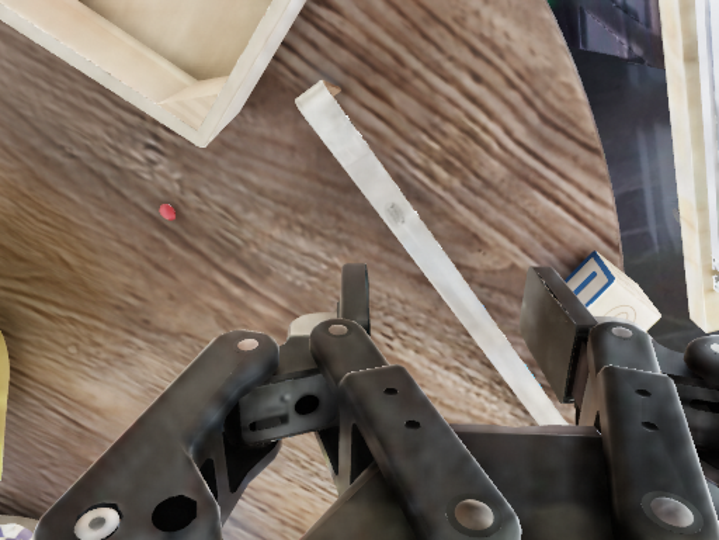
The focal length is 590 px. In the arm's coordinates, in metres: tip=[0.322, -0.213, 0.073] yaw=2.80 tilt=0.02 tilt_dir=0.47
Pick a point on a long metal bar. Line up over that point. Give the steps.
Long metal bar: pixel (367, 168)
Spot straight below the gripper: (412, 188)
Gap right in the image ≈ -0.022 m
Gap up in the image ≈ 0.020 m
Image right, in the arm's axes = (cos(yaw), sin(yaw)) = (cos(2.80), sin(2.80)) = (-0.942, 0.335)
Image up, in the arm's axes = (-sin(yaw), cos(yaw)) = (-0.335, -0.942)
Move = gap right × image right + gap up × image up = -0.022 × (-0.942, 0.335) + 0.020 × (-0.335, -0.942) = (0.014, -0.026) m
Target = tip + move = (0.322, -0.213) + (0.014, -0.026) = (0.336, -0.239) m
Length of the move = √(0.014² + (-0.026)²) = 0.030 m
Lined up already (within 0.02 m)? 0.030 ≥ 0.02, so no
